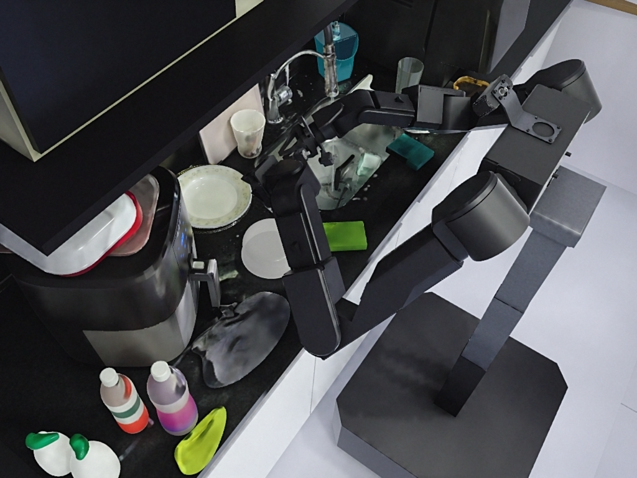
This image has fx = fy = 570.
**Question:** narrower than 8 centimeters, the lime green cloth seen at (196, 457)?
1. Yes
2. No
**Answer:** 1

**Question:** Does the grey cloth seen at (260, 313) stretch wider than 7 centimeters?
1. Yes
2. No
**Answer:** 1

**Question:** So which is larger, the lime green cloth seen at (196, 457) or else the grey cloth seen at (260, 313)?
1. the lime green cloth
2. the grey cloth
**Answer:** 2

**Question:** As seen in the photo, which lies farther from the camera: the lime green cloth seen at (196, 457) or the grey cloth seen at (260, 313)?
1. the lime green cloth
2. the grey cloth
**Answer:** 2

